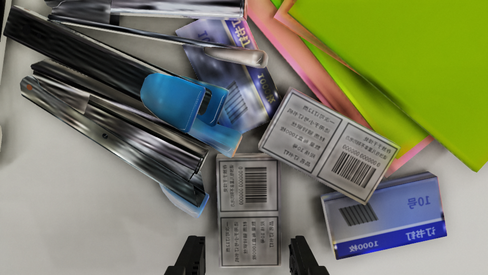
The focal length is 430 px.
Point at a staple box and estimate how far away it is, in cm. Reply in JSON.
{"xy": [244, 215], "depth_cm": 19.4}
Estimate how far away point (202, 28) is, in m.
0.181
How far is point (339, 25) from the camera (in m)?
0.168
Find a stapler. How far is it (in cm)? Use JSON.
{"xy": [200, 101], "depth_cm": 15.1}
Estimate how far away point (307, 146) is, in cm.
17.8
